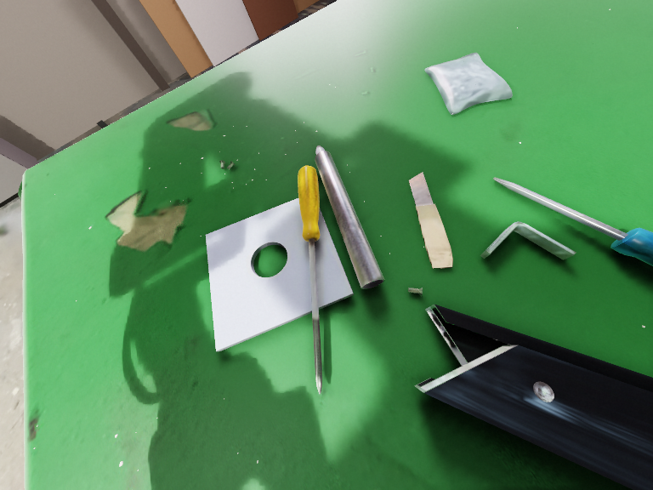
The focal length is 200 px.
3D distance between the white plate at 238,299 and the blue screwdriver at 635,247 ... 29.6 cm
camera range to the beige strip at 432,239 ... 17.8 cm
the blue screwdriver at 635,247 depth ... 14.0 cm
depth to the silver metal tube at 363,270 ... 15.8 cm
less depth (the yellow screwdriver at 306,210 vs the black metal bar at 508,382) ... The black metal bar
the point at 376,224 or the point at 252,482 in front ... The point at 252,482
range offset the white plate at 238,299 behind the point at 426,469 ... 5.7 cm
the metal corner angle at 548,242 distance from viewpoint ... 15.6 cm
